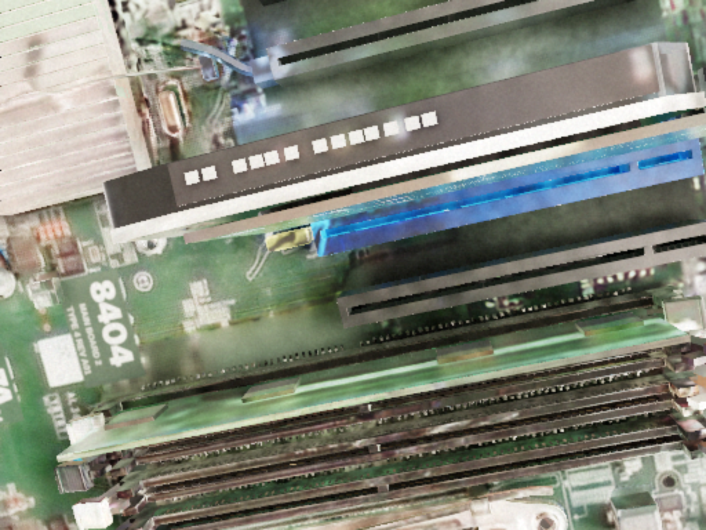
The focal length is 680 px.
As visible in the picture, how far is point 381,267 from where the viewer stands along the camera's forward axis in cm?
17.0

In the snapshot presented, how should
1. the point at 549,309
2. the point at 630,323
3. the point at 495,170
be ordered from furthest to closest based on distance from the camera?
1. the point at 549,309
2. the point at 630,323
3. the point at 495,170

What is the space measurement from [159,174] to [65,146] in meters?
0.07

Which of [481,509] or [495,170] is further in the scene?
[481,509]

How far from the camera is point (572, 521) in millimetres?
173

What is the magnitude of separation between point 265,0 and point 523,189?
76 mm

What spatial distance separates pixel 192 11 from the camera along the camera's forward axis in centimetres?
16.7

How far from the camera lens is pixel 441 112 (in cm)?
9.8

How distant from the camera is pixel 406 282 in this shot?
6.41 inches

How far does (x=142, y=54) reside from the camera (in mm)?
169

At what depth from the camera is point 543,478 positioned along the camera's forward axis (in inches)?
6.78

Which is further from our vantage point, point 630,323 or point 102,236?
point 102,236

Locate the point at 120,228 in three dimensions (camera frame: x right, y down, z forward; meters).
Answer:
(-0.037, -0.006, 0.107)

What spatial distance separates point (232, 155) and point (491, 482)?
109 mm

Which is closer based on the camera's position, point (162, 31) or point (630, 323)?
point (630, 323)

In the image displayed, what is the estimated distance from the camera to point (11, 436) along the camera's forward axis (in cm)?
18.6

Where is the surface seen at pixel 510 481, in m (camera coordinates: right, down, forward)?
(0.041, 0.055, 0.173)

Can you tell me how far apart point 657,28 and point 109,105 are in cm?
12.9

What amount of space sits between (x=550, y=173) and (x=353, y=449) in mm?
82

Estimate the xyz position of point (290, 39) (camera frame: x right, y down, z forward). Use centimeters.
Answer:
(-1.5, -5.5, 16.5)

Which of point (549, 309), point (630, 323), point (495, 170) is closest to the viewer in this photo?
point (495, 170)

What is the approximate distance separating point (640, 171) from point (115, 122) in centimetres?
12.2

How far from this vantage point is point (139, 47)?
0.554ft
